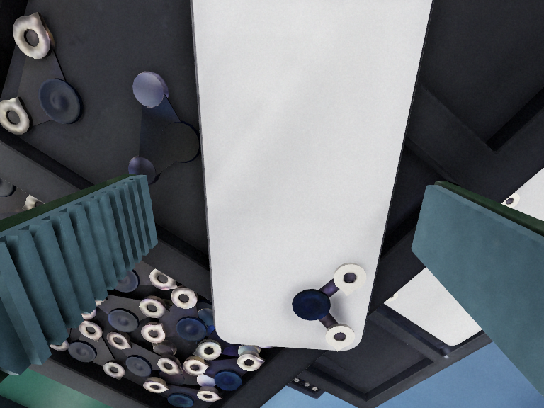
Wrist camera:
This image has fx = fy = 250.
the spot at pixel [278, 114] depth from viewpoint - 87 millimeters.
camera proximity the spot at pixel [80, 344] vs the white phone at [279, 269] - The white phone at [279, 269].
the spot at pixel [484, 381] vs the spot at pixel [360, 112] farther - The spot at pixel [484, 381].
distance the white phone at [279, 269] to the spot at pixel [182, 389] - 120 millimeters.
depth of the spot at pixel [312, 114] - 86 millimeters.
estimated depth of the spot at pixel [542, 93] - 93 millimeters.
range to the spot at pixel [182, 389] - 160 millimeters.
